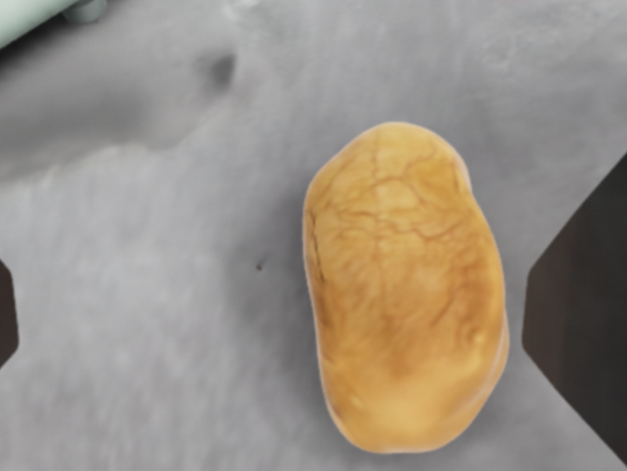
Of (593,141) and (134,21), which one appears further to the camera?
(134,21)

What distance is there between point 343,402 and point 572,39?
0.18 m

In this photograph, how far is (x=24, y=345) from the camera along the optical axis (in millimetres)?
219

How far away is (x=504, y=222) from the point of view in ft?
0.74

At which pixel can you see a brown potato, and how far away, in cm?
[438,304], 15.7 cm

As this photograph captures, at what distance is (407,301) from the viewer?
0.517 feet

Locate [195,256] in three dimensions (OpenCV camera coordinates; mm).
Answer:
(-40, 7, 231)

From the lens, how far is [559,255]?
0.283ft

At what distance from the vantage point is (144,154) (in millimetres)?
260

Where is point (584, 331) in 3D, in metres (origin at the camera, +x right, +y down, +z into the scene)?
(0.031, 0.011, 0.080)

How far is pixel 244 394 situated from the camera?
7.98 inches

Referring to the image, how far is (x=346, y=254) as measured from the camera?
0.17m

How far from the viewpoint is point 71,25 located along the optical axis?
1.014 ft

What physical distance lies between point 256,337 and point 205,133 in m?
0.09

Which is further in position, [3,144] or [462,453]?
[3,144]

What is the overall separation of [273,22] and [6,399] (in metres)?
0.18

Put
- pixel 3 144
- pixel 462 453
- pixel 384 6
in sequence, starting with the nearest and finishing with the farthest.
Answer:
pixel 462 453, pixel 3 144, pixel 384 6

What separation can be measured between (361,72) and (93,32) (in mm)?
126
